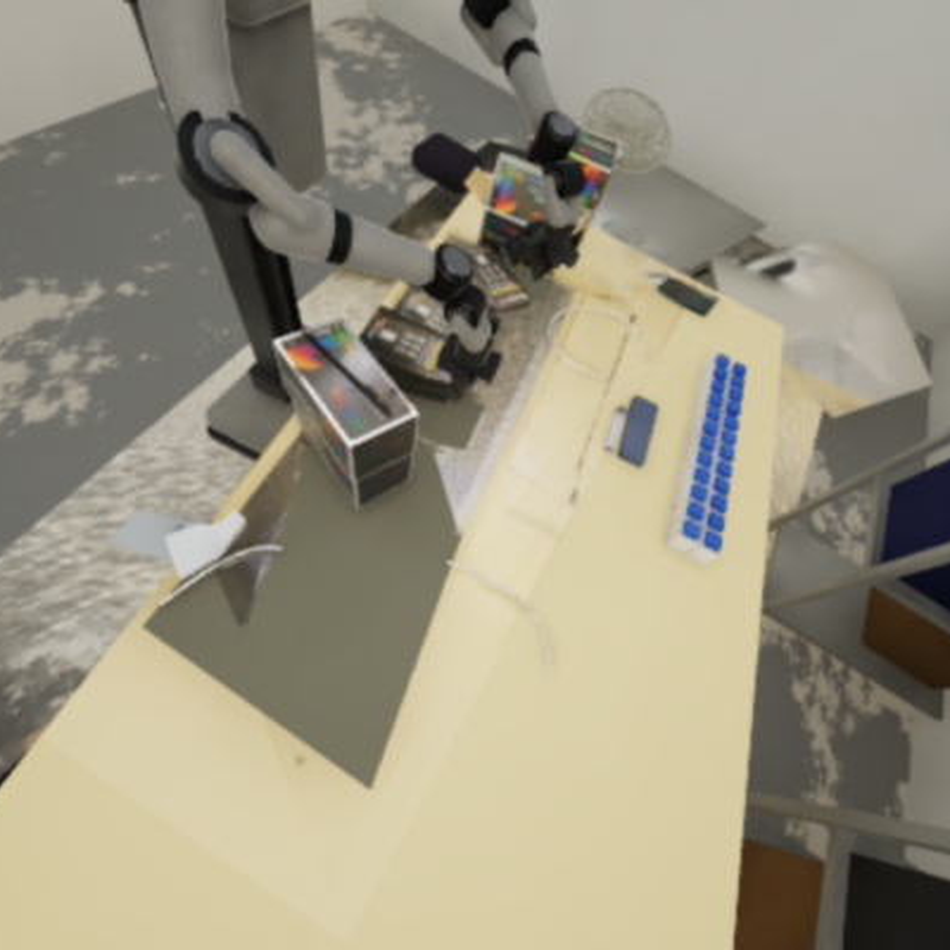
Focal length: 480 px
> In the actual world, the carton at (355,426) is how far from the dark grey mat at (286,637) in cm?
~31.4cm
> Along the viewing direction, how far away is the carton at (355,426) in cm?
~60.0cm
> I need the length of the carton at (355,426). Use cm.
~21.5cm
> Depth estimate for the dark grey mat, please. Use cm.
~65.9cm
